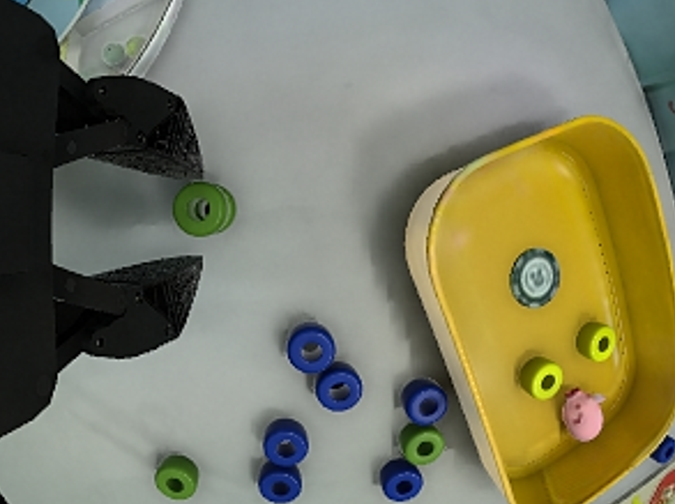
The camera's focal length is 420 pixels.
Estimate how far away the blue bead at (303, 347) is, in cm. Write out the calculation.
Actual size ≈ 2.8 cm
Edges: (286, 347), (336, 347)
Apparent size = 336 - 286 = 50 px
Depth = focal length × actual size / apparent size = 420 × 2.8 / 50 = 23.5 cm
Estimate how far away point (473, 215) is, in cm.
25.7
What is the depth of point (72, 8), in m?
0.192
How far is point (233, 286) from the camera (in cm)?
24.0
